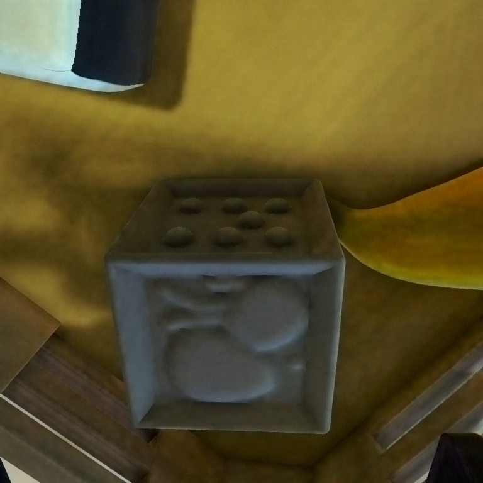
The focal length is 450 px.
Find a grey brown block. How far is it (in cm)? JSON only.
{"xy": [238, 251], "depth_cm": 10.8}
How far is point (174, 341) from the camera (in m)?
0.112
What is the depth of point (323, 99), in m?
0.148
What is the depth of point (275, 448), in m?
0.187
